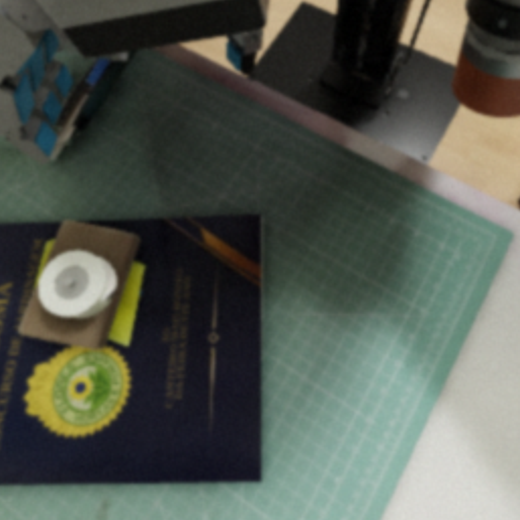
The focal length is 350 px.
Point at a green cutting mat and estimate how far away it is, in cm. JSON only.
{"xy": [419, 272], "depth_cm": 32.3}
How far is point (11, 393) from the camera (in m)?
0.295
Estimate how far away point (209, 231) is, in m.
0.333
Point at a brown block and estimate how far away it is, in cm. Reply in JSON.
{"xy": [49, 326], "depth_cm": 29.6}
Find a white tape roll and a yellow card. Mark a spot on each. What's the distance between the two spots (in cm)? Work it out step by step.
White tape roll: pixel (79, 278), depth ≈ 28.8 cm
Yellow card: pixel (132, 294), depth ≈ 31.7 cm
Gap in the image plane ≈ 3.5 cm
Depth gap = 31.7 − 28.8 = 2.9 cm
Total distance = √(gap in the image plane² + depth gap²) = √(3.5² + 2.9²) = 4.5 cm
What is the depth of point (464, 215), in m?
0.336
